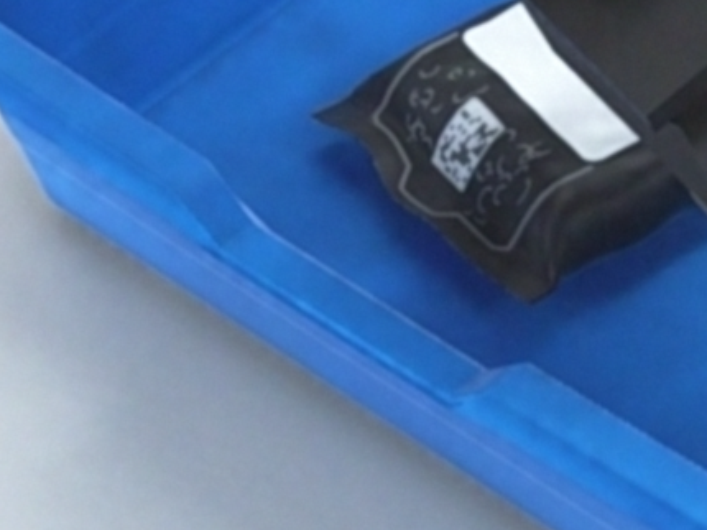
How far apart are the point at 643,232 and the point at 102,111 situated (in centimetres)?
12.6

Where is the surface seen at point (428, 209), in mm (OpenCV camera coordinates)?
(16, -12, 1015)

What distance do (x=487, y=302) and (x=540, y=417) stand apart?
0.132 meters

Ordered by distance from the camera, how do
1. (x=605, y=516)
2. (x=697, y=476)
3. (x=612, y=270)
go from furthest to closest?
(x=612, y=270), (x=605, y=516), (x=697, y=476)

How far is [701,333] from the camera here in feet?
3.281

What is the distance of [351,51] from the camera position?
1077mm

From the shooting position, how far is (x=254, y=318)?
1.002 meters

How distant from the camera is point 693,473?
0.869m

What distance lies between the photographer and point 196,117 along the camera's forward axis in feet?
3.503

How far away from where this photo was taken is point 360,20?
1.085m

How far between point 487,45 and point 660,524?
7.44 inches

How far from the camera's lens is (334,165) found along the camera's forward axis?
3.448 ft

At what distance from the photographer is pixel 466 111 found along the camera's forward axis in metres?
1.017

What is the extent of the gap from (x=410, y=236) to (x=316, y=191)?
0.089 ft

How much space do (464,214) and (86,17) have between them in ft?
0.341

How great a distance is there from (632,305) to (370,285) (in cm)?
5.9

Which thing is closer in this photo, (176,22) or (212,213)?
(212,213)

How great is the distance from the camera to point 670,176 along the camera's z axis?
39.47 inches

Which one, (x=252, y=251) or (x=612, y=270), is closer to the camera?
(x=252, y=251)

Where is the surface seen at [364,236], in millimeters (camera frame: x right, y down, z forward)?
(2, -6, 1034)

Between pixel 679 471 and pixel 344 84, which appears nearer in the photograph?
pixel 679 471

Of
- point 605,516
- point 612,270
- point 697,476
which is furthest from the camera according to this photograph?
point 612,270

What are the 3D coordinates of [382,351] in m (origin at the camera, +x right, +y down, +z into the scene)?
(0.006, 0.017, 0.917)
